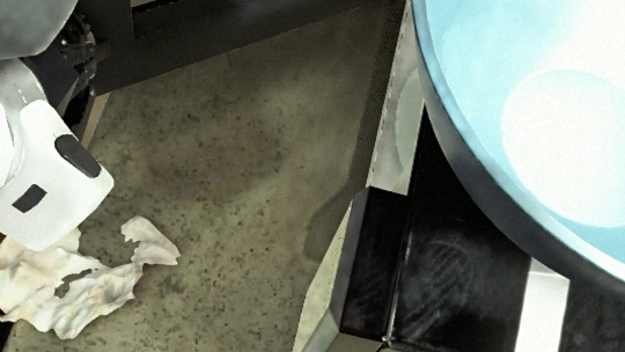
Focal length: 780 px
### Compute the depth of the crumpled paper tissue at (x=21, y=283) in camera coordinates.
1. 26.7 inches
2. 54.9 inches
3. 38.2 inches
1. 26.7 inches

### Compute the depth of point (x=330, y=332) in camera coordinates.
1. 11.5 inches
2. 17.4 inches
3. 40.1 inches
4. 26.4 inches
2. 17.4 inches

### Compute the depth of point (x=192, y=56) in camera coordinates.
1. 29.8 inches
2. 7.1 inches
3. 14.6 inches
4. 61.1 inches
1. 29.8 inches

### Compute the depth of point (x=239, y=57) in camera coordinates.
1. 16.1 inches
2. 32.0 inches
2. 32.0 inches

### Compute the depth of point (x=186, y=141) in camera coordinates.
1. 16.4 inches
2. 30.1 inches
2. 30.1 inches

